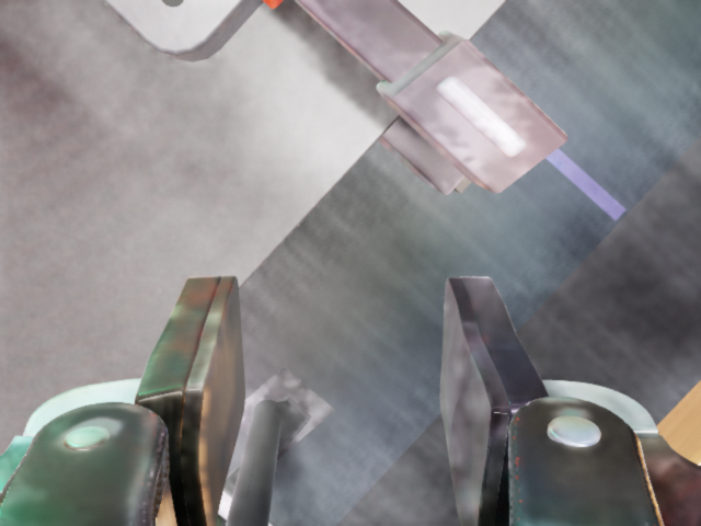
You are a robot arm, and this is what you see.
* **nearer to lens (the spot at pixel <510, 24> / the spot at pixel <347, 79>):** The spot at pixel <347, 79>
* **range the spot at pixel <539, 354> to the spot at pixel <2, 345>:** 0.954m
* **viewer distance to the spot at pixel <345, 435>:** 1.106m
